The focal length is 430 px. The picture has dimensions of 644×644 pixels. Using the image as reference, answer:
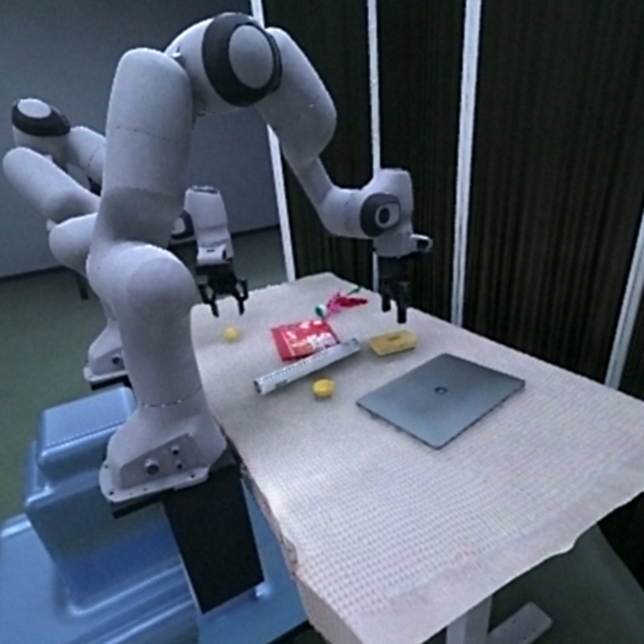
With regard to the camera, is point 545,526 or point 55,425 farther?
point 55,425

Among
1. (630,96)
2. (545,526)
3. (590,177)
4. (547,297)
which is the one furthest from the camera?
(547,297)

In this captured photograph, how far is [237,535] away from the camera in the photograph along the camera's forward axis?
0.809m

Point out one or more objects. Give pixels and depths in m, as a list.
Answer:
- grey laptop (447,386): 0.903 m

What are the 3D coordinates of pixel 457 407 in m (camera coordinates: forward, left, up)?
(0.832, -0.264, -0.173)

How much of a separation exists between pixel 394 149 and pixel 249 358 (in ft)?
3.430

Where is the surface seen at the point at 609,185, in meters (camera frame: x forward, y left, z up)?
(1.138, -0.723, 0.333)

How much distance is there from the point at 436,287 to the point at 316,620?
51.25 inches

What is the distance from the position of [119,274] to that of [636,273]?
4.025ft

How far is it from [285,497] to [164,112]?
57.5 cm

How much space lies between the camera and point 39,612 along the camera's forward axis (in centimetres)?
87.8

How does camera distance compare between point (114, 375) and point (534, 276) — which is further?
point (534, 276)

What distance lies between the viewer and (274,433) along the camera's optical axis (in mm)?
833

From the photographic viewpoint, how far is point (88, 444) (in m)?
0.827

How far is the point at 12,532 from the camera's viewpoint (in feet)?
3.593

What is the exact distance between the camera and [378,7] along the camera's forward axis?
159.1cm

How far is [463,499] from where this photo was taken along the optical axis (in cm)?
63.3

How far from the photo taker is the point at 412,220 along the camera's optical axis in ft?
5.621
